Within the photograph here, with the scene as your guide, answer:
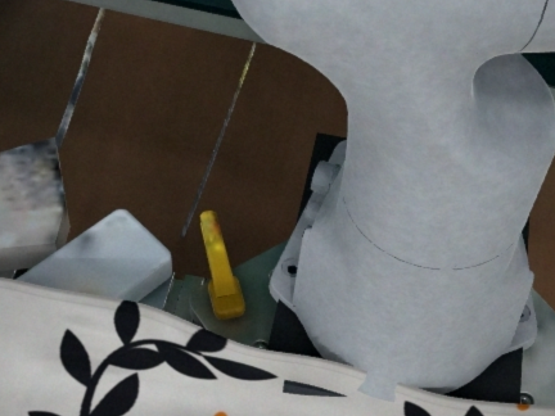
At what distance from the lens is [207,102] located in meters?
1.87

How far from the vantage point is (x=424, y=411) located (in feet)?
2.13

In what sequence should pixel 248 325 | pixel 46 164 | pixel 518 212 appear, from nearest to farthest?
pixel 518 212 < pixel 248 325 < pixel 46 164

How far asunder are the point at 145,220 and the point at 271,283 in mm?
1036

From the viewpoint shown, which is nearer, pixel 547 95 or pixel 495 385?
pixel 547 95

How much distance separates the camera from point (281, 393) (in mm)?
675

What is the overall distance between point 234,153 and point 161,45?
0.31 metres

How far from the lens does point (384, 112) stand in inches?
17.54

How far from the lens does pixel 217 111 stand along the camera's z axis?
1.85 m

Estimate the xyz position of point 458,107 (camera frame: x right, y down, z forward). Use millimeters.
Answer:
(82, -46, 443)

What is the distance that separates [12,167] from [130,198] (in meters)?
0.95

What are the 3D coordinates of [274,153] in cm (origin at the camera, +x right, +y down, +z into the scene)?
(-0.6, -10.0, 179.9)

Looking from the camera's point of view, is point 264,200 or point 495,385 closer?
point 495,385

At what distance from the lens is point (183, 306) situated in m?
0.75

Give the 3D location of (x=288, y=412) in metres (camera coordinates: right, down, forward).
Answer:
(0.007, 0.140, 0.678)

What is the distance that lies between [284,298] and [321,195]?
9.4 centimetres

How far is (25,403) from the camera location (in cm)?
66.0

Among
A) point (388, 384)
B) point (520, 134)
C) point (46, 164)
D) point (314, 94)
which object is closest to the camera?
point (520, 134)

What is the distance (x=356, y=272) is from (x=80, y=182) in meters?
1.22

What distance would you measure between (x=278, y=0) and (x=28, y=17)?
1.70m

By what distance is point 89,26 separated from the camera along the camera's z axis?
6.473 ft

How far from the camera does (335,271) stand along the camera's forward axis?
0.61m

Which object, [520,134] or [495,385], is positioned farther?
[495,385]
